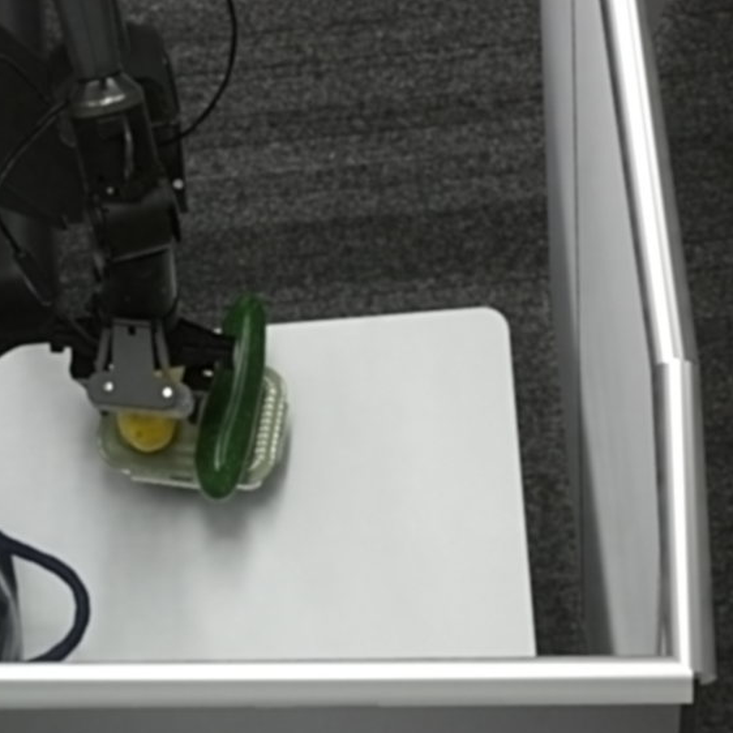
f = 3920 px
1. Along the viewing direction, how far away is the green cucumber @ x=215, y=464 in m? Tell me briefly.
The camera is 3.04 metres from the green cucumber @ x=215, y=464.
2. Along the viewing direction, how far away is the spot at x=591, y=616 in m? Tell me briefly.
The camera is 3.54 metres from the spot at x=591, y=616.
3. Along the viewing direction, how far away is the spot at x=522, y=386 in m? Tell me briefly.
The camera is 3.91 metres from the spot at x=522, y=386.
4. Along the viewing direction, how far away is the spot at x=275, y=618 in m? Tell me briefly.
The camera is 3.11 metres from the spot at x=275, y=618.
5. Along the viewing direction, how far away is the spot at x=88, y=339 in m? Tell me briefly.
The camera is 3.00 metres from the spot at x=88, y=339.
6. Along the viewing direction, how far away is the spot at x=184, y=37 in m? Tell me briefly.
The camera is 4.07 metres from the spot at x=184, y=37.
